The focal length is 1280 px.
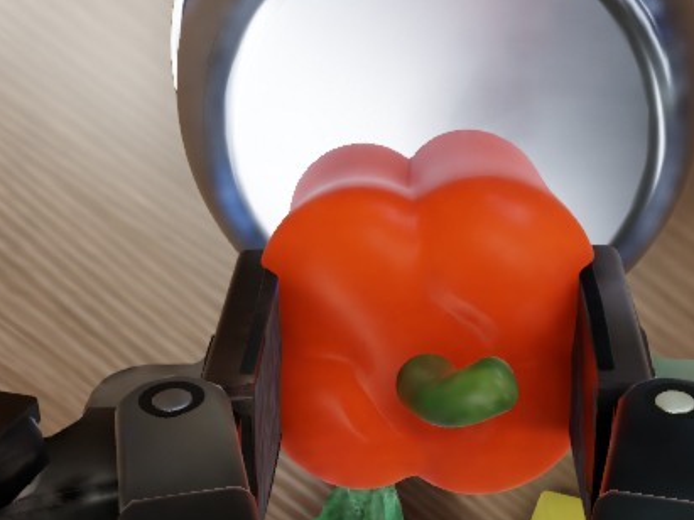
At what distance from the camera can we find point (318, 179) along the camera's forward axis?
0.624 ft

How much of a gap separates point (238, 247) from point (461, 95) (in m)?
0.055

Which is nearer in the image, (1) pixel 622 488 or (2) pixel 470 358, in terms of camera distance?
(1) pixel 622 488

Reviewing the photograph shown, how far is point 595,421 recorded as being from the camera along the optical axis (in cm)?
14.2

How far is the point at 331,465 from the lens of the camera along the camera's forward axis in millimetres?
169

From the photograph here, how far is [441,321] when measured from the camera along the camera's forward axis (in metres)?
0.160

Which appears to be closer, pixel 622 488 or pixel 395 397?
pixel 622 488

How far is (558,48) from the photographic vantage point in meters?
0.227

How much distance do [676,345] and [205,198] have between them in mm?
125

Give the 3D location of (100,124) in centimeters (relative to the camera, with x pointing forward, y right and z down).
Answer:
(29.2, -5.5, -3.1)

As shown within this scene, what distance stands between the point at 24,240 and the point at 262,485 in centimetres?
17.0

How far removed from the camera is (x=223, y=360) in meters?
0.146

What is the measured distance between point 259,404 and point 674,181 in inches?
4.82

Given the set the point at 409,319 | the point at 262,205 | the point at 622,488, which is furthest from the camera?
the point at 262,205

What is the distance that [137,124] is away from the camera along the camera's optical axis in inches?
11.48

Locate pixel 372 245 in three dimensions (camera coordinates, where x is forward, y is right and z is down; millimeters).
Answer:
(160, 3, -2)

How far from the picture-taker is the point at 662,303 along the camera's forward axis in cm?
30.3
